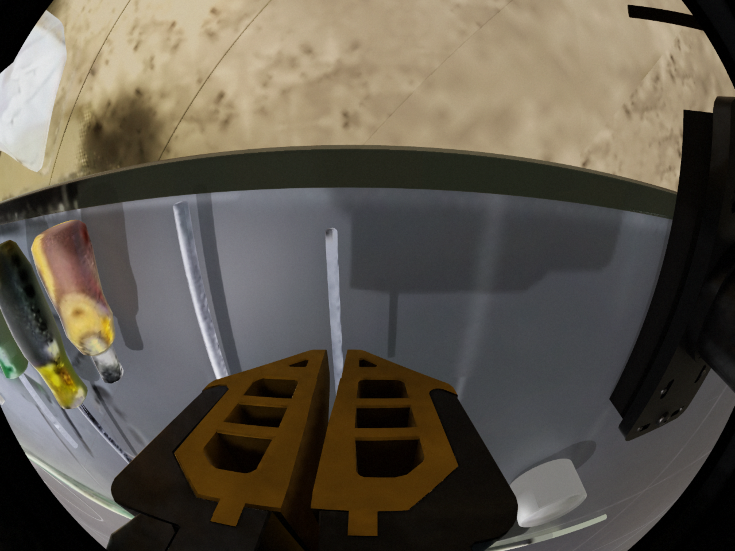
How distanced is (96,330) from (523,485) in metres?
0.281

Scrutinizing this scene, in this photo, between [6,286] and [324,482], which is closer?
[324,482]

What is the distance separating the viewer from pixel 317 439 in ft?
0.212

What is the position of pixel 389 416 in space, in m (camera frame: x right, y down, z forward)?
(0.004, 0.029, 0.060)

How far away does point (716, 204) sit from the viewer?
7.5 cm

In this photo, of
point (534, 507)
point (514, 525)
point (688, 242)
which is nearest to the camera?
point (688, 242)

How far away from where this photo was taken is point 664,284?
11.7 centimetres

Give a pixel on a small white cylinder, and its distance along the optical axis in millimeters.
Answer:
(537,491), 168 millimeters

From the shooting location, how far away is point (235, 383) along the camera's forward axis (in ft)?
0.216

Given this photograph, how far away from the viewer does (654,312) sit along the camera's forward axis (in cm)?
12.4

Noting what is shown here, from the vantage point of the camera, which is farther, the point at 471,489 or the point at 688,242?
the point at 688,242

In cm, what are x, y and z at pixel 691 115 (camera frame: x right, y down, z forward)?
(15.1, -7.5, 7.9)

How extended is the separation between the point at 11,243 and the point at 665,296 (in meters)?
0.350

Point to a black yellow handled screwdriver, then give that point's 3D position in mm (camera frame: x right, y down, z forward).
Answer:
(24, 310), at (-184, 19, 99)

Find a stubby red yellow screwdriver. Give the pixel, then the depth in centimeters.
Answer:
(70, 265), 9.0 centimeters

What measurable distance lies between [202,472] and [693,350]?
19.4cm

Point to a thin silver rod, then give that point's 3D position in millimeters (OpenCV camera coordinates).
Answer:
(333, 270), at (-9, -1, 80)

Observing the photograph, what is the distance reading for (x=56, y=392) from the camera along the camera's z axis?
0.405 feet

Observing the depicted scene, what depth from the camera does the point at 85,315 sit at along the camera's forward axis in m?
0.101

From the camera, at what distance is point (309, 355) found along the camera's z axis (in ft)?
0.278

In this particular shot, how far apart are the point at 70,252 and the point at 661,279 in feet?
0.913
